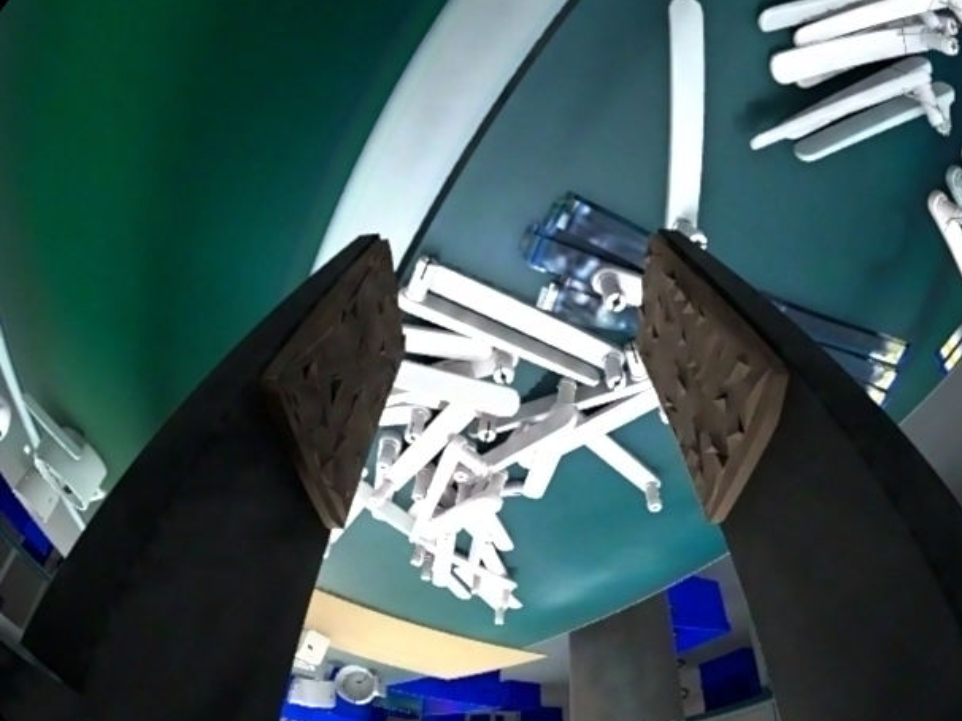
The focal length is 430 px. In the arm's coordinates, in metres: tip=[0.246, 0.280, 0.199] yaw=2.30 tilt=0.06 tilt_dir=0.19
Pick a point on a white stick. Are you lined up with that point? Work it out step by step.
White stick: pixel (842, 23)
Where the gripper would land: (523, 180)
Gap right in the picture ~ 0.130 m
Gap up in the picture ~ 0.087 m
Picture right, in the arm's axes = (cos(yaw), sin(yaw)) = (cos(2.30), sin(2.30)) = (-0.666, 0.746)
Picture up, in the arm's axes = (-sin(yaw), cos(yaw)) = (-0.746, -0.666)
Move = gap right * picture right + gap up * picture up = 0.130 * (-0.666, 0.746) + 0.087 * (-0.746, -0.666) = (-0.151, 0.039) m
New position = tip + move = (0.246, 0.280) + (-0.151, 0.039) = (0.095, 0.319) m
Distance to move = sqrt((-0.151)**2 + 0.039**2) = 0.156 m
Lined up (within 0.02 m)? 0.156 >= 0.02, so no
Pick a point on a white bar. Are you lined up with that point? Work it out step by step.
White bar: pixel (689, 43)
Where the gripper would land: (523, 180)
Gap right in the picture ~ 0.065 m
Gap up in the picture ~ 0.062 m
Picture right, in the arm's axes = (cos(yaw), sin(yaw)) = (cos(2.30), sin(2.30)) = (-0.666, 0.746)
Picture up, in the arm's axes = (-sin(yaw), cos(yaw)) = (-0.746, -0.666)
Move = gap right * picture right + gap up * picture up = 0.065 * (-0.666, 0.746) + 0.062 * (-0.746, -0.666) = (-0.090, 0.007) m
New position = tip + move = (0.246, 0.280) + (-0.090, 0.007) = (0.156, 0.287) m
Distance to move = sqrt((-0.090)**2 + 0.007**2) = 0.090 m
Lined up (within 0.02 m)? 0.090 >= 0.02, so no
